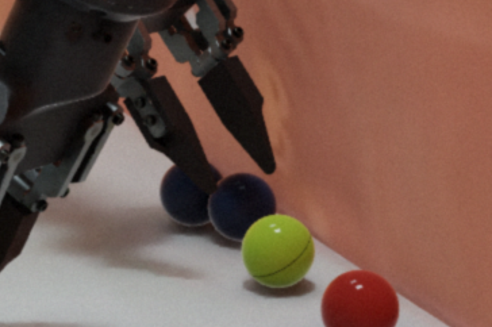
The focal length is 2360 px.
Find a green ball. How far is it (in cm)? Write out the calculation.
Position in the image: (275, 239)
Edge pixels: (242, 251), (314, 251)
Apparent size = 314 - 242 = 72 px
Actual size ≈ 3.4 cm
Distance = focal length × actual size / apparent size = 2360 × 3.4 / 72 = 111.4 cm
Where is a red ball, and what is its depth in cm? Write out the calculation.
Position in the image: (346, 318)
Edge pixels: (320, 309), (398, 309)
Apparent size = 398 - 320 = 78 px
Actual size ≈ 3.4 cm
Distance = focal length × actual size / apparent size = 2360 × 3.4 / 78 = 102.9 cm
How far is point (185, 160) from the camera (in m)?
1.11
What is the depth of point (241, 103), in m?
1.14
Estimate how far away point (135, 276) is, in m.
1.13
